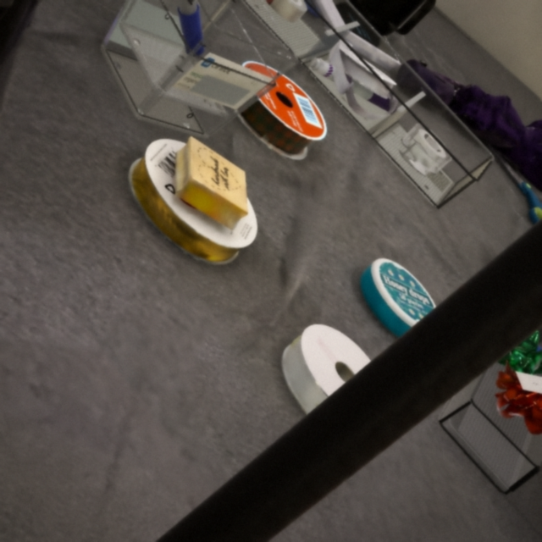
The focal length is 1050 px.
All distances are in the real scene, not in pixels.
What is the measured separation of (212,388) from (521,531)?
0.298 metres

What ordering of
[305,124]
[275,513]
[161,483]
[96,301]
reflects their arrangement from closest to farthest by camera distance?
[275,513] < [161,483] < [96,301] < [305,124]

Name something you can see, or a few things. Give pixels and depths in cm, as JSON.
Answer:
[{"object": "orange-red gift bow", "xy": [517, 395], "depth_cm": 86.7}, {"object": "clear bin", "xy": [248, 32], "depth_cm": 84.2}, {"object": "clear box", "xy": [209, 103], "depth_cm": 80.6}, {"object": "small tan wooden block", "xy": [227, 191], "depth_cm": 71.8}]

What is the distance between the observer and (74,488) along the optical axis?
507 mm

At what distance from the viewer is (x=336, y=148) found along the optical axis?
1.049 meters

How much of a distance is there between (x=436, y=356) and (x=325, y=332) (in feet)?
1.453

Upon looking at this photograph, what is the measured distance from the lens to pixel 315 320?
0.785 meters

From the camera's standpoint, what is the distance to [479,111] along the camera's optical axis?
1.383m

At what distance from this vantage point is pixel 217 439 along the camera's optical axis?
1.999 feet

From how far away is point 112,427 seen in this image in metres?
0.554

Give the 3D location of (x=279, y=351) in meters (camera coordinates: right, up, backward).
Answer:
(0.006, -0.055, -0.722)

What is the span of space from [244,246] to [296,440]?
1.405ft

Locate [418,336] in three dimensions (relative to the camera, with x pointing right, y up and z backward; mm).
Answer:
(42, -19, -298)

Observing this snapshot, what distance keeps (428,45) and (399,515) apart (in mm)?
1065

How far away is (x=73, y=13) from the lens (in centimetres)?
84.1

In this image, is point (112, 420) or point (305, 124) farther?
point (305, 124)

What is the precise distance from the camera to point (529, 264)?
0.280 meters

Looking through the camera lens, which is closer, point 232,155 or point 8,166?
point 8,166
